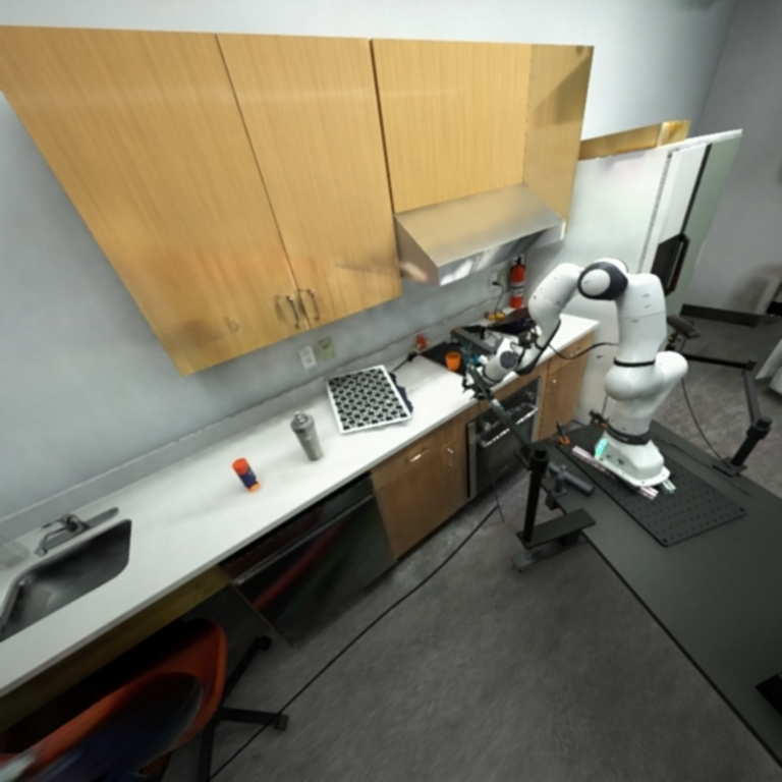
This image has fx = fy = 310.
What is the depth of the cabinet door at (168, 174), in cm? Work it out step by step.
Real size ~ 45.0 cm
Opposite edges: (74, 206), (251, 147)
Size in the image = sqrt((251 - 74)**2 + (206 - 147)**2) = 187 px
Depth = focal length * real size / size in the image = 310 * 45.0 / 187 = 74.6 cm
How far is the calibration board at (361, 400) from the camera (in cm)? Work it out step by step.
Real size ~ 32.4 cm
Opposite edges: (333, 407), (398, 392)
Size in the image = sqrt((398 - 333)**2 + (407 - 392)**2) = 67 px
Depth = focal length * real size / size in the image = 310 * 32.4 / 67 = 149.9 cm
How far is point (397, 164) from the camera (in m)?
1.104
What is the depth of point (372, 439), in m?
1.339
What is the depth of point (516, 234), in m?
1.269
